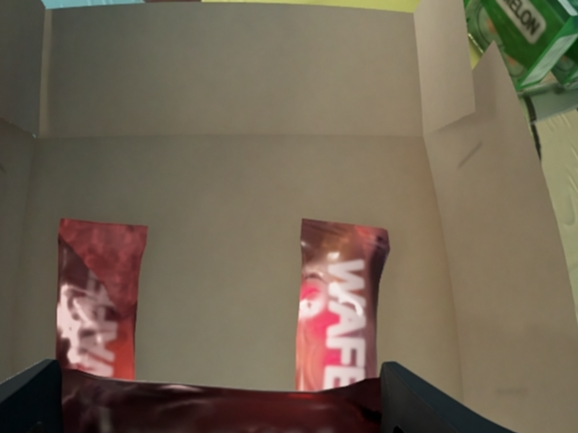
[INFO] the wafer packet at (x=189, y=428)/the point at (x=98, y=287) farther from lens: the point at (x=98, y=287)
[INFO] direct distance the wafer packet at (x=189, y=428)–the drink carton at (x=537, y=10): 23.9 cm
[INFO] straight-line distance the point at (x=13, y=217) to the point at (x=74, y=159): 4.0 cm
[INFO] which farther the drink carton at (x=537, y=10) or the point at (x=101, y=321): the drink carton at (x=537, y=10)
